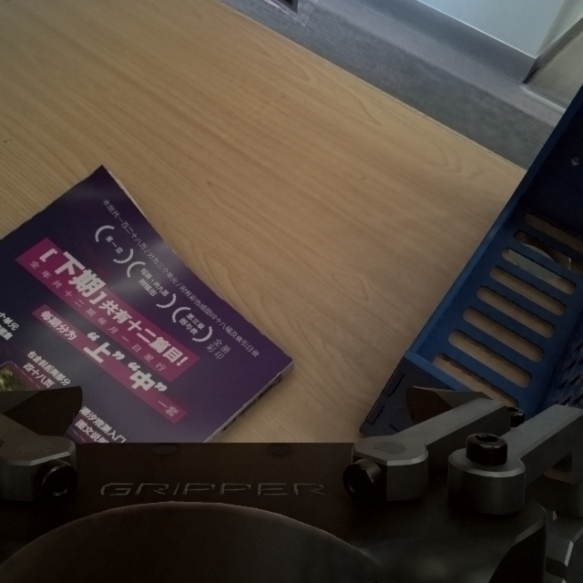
Could you say whether point [307, 155] or point [252, 215] is closer to the end effector tips?
Answer:
point [252, 215]
